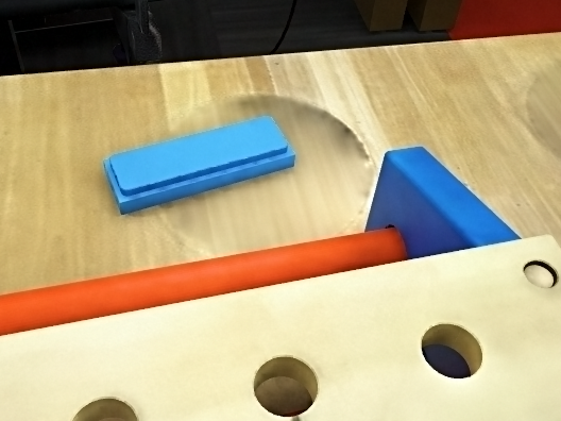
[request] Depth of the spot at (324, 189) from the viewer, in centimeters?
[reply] roughly 35.5 centimeters
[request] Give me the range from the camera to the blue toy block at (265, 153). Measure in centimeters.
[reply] roughly 35.0 centimeters
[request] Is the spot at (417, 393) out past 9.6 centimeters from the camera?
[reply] yes
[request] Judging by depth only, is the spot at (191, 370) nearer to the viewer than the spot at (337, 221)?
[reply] yes
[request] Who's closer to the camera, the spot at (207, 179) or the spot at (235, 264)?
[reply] the spot at (235, 264)
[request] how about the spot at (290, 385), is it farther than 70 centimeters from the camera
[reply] no
